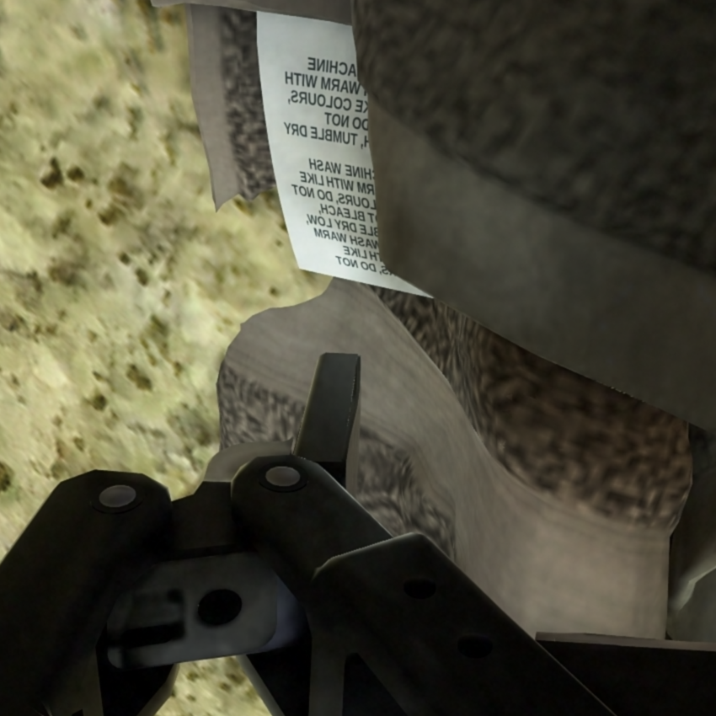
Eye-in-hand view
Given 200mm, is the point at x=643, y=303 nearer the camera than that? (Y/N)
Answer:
Y.
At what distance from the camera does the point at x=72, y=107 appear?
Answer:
227mm.
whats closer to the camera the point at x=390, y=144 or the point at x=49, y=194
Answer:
The point at x=390, y=144.
